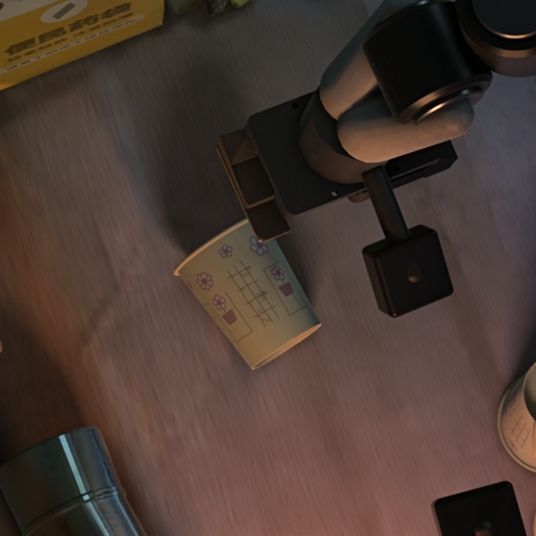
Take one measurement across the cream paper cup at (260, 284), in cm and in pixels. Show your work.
True size ≈ 6.1 cm
Edge pixels: (214, 320), (288, 264)
Apparent size = √((288 − 214)² + (320 − 264)²) = 93 px
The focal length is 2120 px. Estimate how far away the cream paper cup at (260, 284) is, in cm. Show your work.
Distance from the camera = focal length × true size ÷ apparent size = 2120 × 6.1 ÷ 93 = 139.1 cm
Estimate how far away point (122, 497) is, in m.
1.358
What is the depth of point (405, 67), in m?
1.128
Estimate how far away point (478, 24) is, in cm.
109.8
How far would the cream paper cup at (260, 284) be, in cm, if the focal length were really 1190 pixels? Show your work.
Distance from the camera = focal length × true size ÷ apparent size = 1190 × 6.1 ÷ 93 = 78.1 cm
